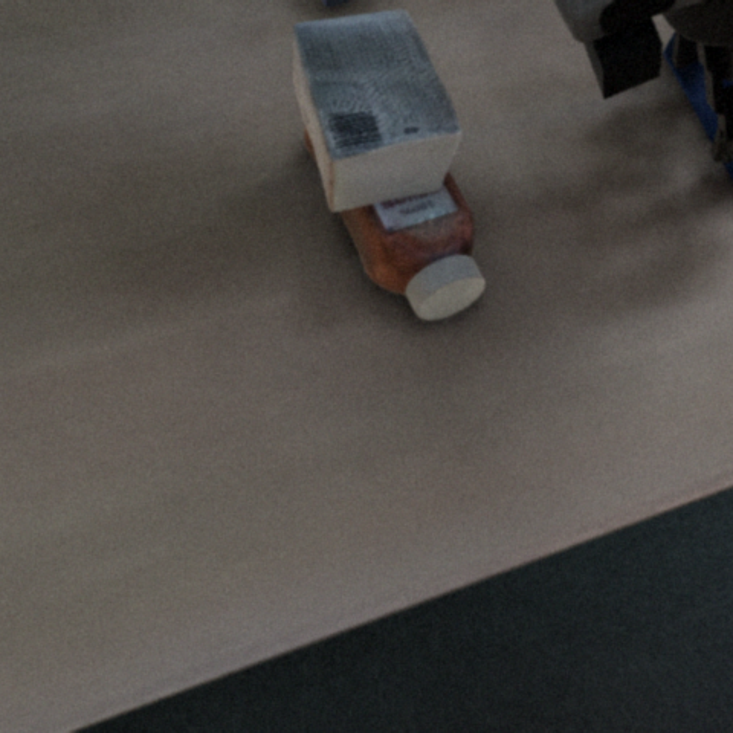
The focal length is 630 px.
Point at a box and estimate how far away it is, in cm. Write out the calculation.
Location: (355, 83)
Endpoints: (350, 15), (403, 196)
Size in the image = √((403 - 350)² + (196 - 15)²) = 189 px
Real size ≈ 10.5 cm
Depth = focal length × real size / size in the image = 630 × 10.5 / 189 = 35.0 cm
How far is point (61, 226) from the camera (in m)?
0.394
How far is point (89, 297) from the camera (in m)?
0.373
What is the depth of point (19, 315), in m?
0.367
